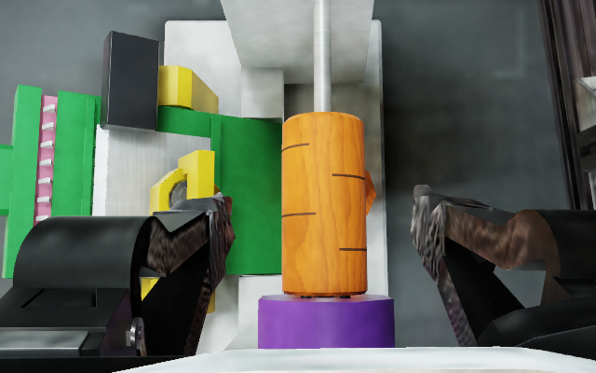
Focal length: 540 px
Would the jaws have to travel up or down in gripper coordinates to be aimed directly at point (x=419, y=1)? up
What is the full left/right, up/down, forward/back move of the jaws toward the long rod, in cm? 0.0 to the left / 5.8 up / 3.5 forward
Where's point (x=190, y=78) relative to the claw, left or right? left
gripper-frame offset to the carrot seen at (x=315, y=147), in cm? 0.2 to the left / 1.9 up / 0.7 forward
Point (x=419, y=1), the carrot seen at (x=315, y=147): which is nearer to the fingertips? carrot
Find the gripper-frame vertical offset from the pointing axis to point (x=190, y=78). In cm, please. 3.4 up
